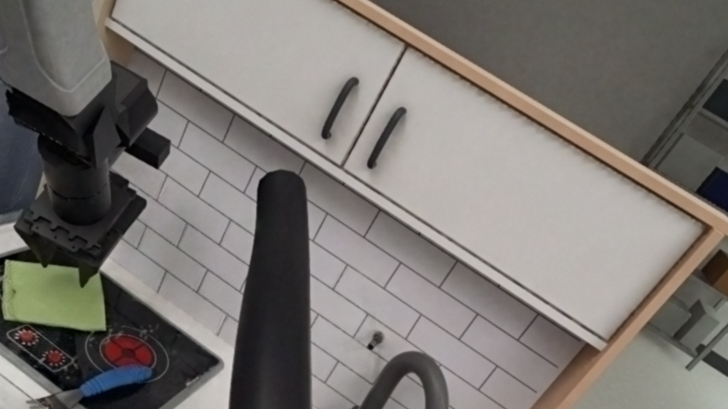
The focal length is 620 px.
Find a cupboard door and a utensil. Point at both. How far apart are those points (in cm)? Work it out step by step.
Cupboard door: at (438, 118), depth ≈ 55.7 cm
Utensil: at (117, 378), depth ≈ 62.4 cm
Difference across the image ≈ 39.6 cm
Depth difference = 62.4 - 55.7 = 6.7 cm
Total distance = sqrt(difference across the image^2 + depth difference^2) = sqrt(39.6^2 + 6.7^2) = 40.2 cm
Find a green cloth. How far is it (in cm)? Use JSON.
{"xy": [52, 294], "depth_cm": 69.2}
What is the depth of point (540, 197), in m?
0.546
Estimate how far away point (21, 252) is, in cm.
73.7
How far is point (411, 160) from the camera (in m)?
0.577
